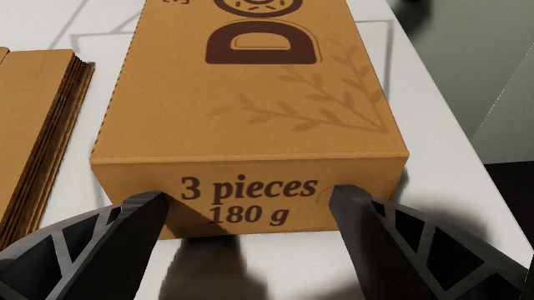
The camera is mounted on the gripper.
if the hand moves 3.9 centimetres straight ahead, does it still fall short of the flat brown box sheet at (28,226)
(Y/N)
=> N
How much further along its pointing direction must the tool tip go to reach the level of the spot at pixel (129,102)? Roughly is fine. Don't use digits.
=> one centimetre
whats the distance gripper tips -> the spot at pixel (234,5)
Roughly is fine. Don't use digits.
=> nine centimetres
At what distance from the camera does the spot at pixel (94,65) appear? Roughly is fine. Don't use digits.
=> twenty-two centimetres
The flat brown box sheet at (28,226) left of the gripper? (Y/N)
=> Y
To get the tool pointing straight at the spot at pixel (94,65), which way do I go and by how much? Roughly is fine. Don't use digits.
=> left: ten centimetres, up: three centimetres
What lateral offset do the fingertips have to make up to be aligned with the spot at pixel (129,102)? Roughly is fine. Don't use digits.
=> left: four centimetres
